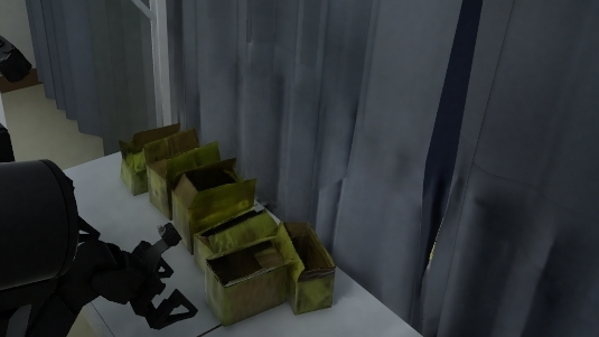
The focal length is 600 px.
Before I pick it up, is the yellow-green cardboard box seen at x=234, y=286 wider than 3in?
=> yes
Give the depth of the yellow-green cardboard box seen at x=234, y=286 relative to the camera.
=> ~44.6in
